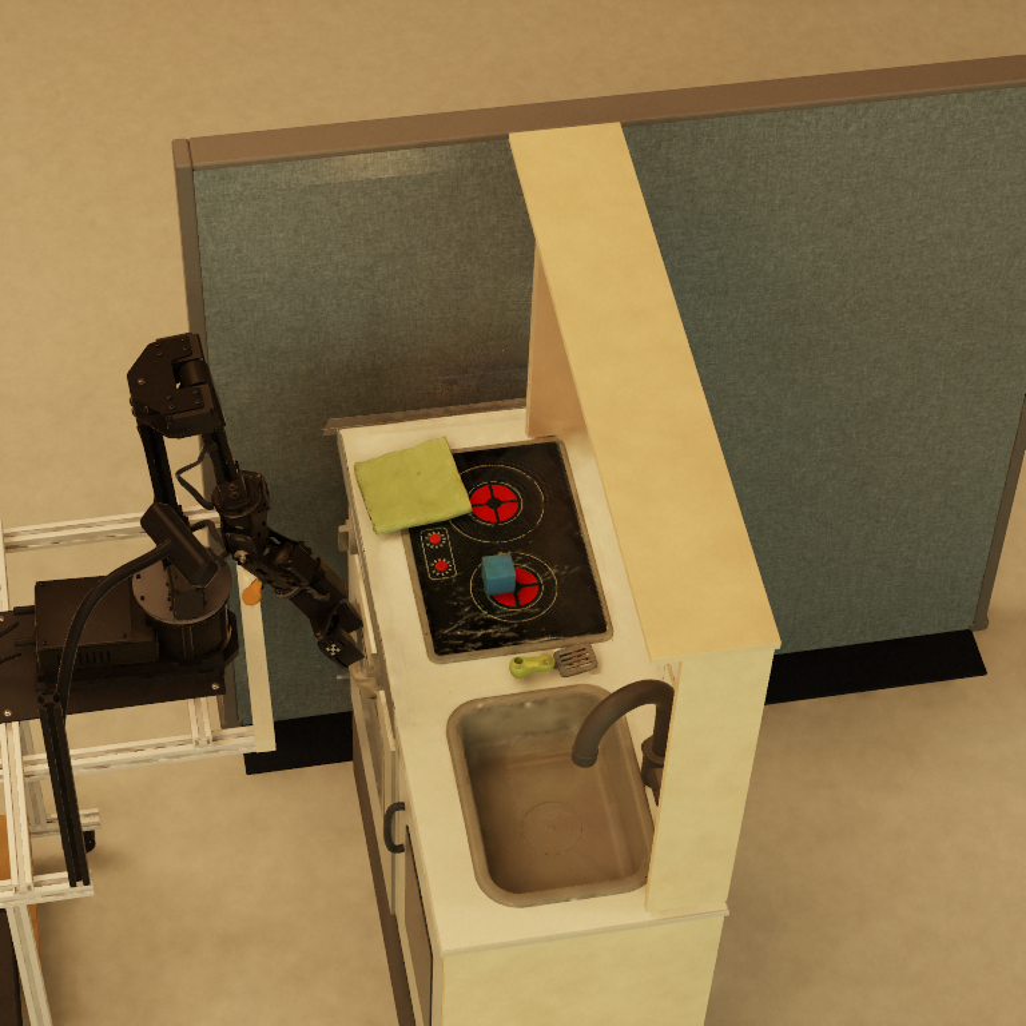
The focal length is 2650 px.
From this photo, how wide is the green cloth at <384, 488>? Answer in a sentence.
A grasp on the green cloth at <384, 488> requires a jaw opening of about 11 centimeters.
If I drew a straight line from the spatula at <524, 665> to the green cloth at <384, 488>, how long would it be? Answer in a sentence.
The segment joining the spatula at <524, 665> and the green cloth at <384, 488> has a length of 28 centimeters.
